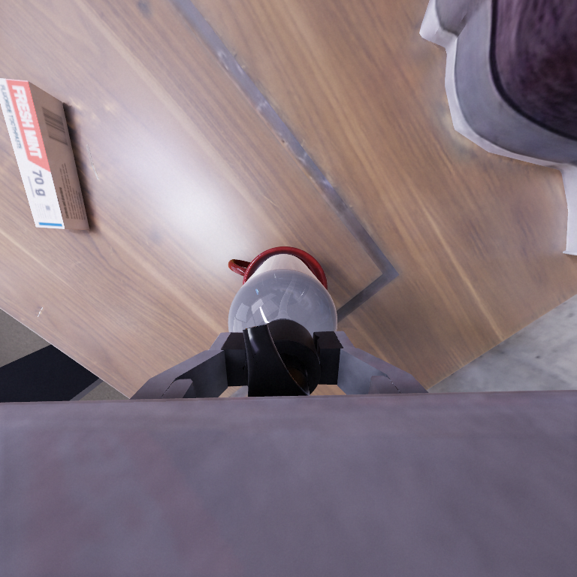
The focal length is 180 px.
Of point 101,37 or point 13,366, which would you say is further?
point 13,366

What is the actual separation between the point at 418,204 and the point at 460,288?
14.8cm

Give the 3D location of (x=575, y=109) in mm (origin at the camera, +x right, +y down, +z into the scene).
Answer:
(250, -156, 157)

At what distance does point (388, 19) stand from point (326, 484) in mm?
378

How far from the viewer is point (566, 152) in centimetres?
20.1

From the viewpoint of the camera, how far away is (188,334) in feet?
0.96

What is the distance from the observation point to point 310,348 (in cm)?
7.1

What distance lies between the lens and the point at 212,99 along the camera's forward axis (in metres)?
0.21

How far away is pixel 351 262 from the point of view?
26.6 centimetres

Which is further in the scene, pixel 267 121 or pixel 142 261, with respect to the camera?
pixel 142 261

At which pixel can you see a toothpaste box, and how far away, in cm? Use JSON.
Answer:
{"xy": [27, 116], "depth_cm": 18.9}

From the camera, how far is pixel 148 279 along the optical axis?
26.7 centimetres

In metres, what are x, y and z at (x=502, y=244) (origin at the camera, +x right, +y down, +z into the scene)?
(0.314, -0.064, 0.263)

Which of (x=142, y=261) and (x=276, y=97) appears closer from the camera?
(x=276, y=97)

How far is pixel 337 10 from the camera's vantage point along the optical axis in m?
0.19

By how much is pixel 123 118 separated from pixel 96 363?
0.36 meters

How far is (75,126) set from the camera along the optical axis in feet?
0.71
